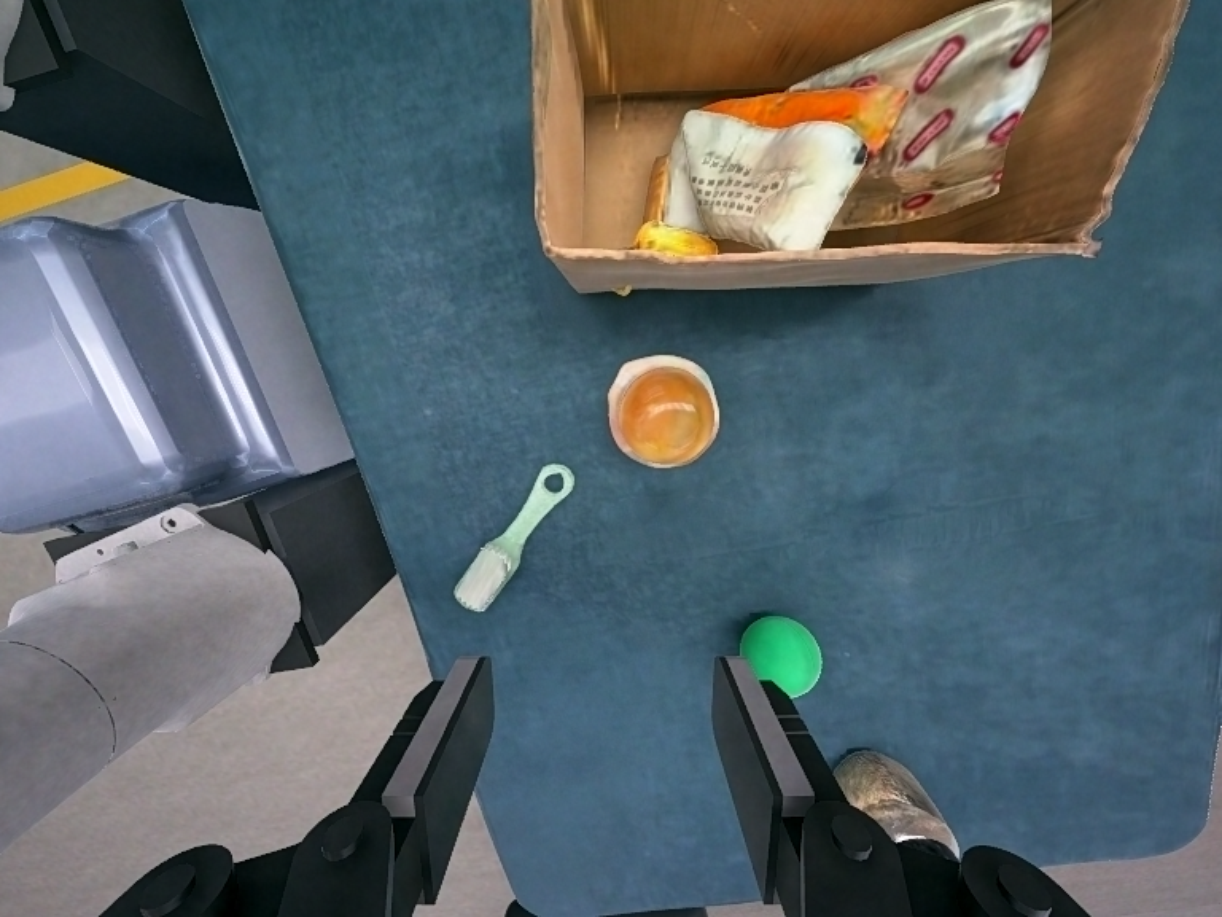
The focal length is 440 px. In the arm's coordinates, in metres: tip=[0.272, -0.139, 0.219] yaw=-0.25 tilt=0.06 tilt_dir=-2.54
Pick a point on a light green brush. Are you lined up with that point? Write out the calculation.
Light green brush: pixel (482, 588)
Where the gripper would land: (620, 449)
Error right in the picture ≈ -0.120 m
Error up in the picture ≈ -0.124 m
Picture right, in the arm's axes = (cos(yaw), sin(yaw)) = (cos(-0.25), sin(-0.25)) = (0.969, -0.247)
Picture up, in the arm's axes = (-sin(yaw), cos(yaw)) = (0.247, 0.969)
Move = error right × picture right + error up × picture up = -0.120 × (0.969, -0.247) + (-0.124) × (0.247, 0.969) = (-0.147, -0.091) m
Target = tip + move = (0.272, -0.139) + (-0.147, -0.091) = (0.125, -0.230) m
Distance to move = √((-0.147)² + (-0.091)²) = 0.173 m
Lined up (within 0.02 m)? 0.173 ≥ 0.02, so no
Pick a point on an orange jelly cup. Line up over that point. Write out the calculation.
Orange jelly cup: pixel (664, 427)
Where the gripper would land: (620, 449)
Error right in the picture ≈ 0.031 m
Error up in the picture ≈ 0.029 m
Picture right, in the arm's axes = (cos(yaw), sin(yaw)) = (cos(-0.25), sin(-0.25)) = (0.969, -0.247)
Picture up, in the arm's axes = (-sin(yaw), cos(yaw)) = (0.247, 0.969)
Move = error right × picture right + error up × picture up = 0.031 × (0.969, -0.247) + 0.029 × (0.247, 0.969) = (0.037, 0.020) m
Target = tip + move = (0.272, -0.139) + (0.037, 0.020) = (0.309, -0.119) m
Distance to move = √(0.037² + 0.020²) = 0.042 m
Lined up before the move (within 0.02 m)? 0.042 ≥ 0.02, so no
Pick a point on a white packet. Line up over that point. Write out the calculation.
White packet: pixel (809, 167)
Where the gripper would land: (620, 449)
Error right in the picture ≈ 0.099 m
Error up in the picture ≈ 0.174 m
Picture right, in the arm's axes = (cos(yaw), sin(yaw)) = (cos(-0.25), sin(-0.25)) = (0.969, -0.247)
Picture up, in the arm's axes = (-sin(yaw), cos(yaw)) = (0.247, 0.969)
Move = error right × picture right + error up × picture up = 0.099 × (0.969, -0.247) + 0.174 × (0.247, 0.969) = (0.139, 0.144) m
Target = tip + move = (0.272, -0.139) + (0.139, 0.144) = (0.411, 0.005) m
Distance to move = √(0.139² + 0.144²) = 0.200 m
Lined up before the move (within 0.02 m)? 0.200 ≥ 0.02, so no
